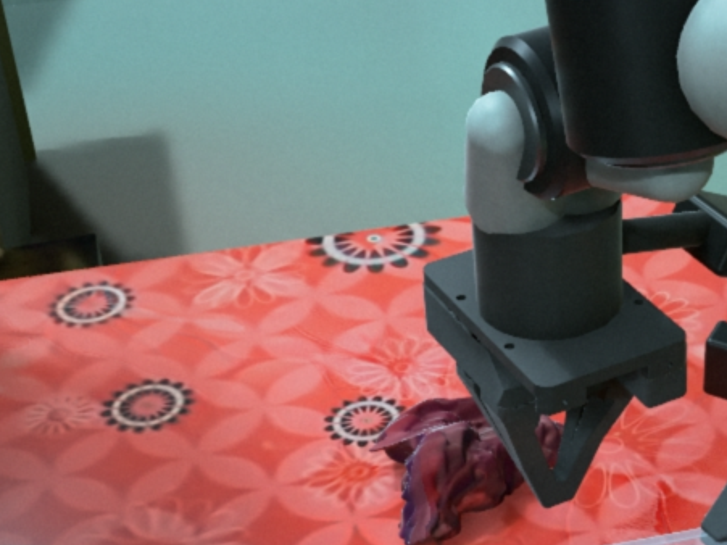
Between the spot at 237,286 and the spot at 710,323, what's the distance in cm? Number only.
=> 35.3
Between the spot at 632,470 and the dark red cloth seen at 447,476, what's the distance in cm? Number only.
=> 12.8
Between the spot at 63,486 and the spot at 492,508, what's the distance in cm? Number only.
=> 27.8
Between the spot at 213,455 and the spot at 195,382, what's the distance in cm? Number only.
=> 8.7
